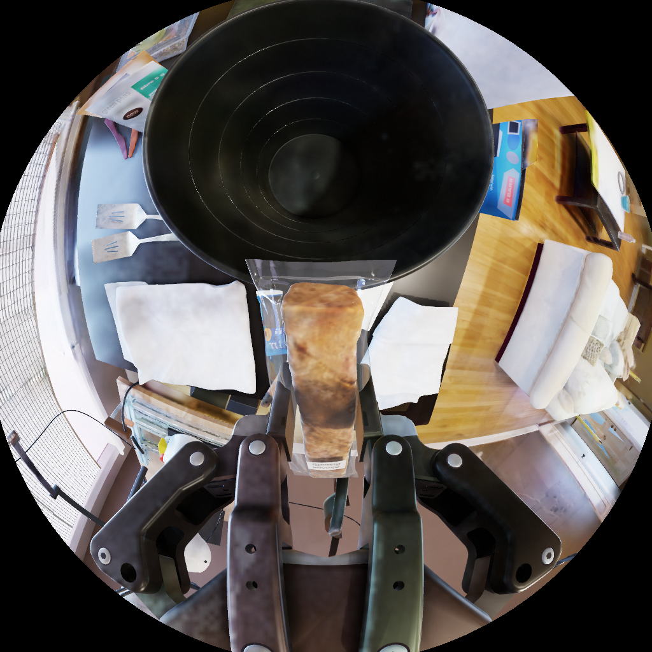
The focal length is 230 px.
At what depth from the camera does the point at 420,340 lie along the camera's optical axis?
46.6cm

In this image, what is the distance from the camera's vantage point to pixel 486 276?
48.98 inches

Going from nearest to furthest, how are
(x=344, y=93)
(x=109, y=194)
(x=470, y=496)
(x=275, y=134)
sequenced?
(x=470, y=496) → (x=344, y=93) → (x=275, y=134) → (x=109, y=194)

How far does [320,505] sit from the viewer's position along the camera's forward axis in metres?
1.273

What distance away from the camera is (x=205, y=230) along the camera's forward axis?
0.509 feet

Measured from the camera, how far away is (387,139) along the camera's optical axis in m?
0.238

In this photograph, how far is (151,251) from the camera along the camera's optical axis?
37.2cm

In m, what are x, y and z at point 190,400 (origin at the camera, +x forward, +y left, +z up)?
(0.615, 0.419, -0.229)

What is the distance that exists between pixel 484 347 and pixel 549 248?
35.74 inches

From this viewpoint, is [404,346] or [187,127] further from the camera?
[404,346]

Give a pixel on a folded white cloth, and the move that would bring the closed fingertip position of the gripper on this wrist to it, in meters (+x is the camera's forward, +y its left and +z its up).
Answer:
(405, 354), offset (0.372, -0.169, -0.036)

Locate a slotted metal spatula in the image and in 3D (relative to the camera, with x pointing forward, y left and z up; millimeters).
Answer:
(102, 214), at (281, 456, 227)

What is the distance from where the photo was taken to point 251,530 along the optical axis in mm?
36

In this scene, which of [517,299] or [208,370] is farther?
[517,299]

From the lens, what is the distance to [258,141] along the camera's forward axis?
25.5 cm

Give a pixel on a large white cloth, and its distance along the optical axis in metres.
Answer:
(204, 340), 0.448 metres

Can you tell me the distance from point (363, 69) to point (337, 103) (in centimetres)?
8.5

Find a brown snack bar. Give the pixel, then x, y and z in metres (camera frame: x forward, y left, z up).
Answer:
(313, 343), at (0.069, 0.004, -0.005)

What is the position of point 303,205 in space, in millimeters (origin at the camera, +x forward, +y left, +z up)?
(367, 39, 208)

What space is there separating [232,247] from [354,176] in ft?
0.976

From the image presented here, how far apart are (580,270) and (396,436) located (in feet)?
5.697
